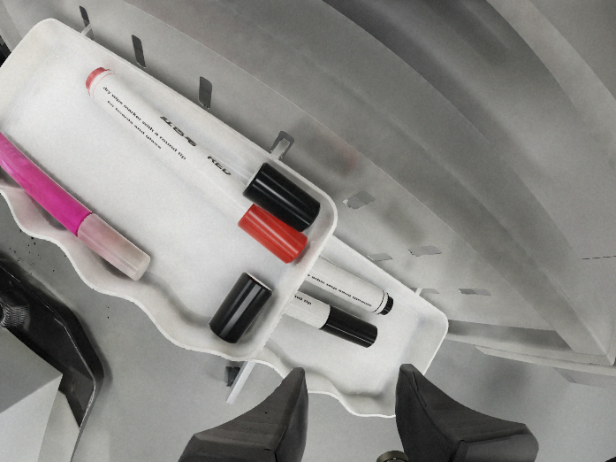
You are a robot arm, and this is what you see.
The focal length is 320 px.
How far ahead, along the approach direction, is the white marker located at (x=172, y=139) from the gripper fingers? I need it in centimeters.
~1.3 cm
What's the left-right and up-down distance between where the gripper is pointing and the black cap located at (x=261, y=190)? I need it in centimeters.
left 3.6 cm, then up 8.3 cm
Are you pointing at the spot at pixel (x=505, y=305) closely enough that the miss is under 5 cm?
no
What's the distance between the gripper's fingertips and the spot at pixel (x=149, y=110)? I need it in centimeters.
~15.4 cm
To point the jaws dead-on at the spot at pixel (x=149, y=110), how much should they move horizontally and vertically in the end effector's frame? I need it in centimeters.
left 9.2 cm, then up 12.3 cm
